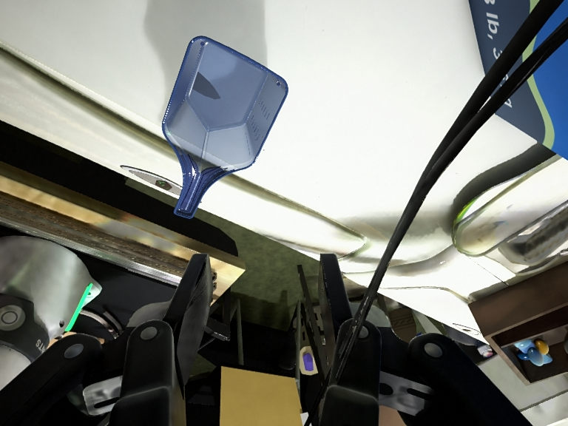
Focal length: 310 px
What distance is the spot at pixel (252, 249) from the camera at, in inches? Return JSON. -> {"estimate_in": 67.0}
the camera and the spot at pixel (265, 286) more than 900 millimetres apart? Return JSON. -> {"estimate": true}
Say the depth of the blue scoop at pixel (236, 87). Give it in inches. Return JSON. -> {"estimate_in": 9.9}
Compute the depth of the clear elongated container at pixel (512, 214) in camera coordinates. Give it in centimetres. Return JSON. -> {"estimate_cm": 36.0}
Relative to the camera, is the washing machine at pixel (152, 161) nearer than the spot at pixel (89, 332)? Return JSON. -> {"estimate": true}
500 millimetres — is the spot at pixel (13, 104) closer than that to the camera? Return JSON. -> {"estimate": true}
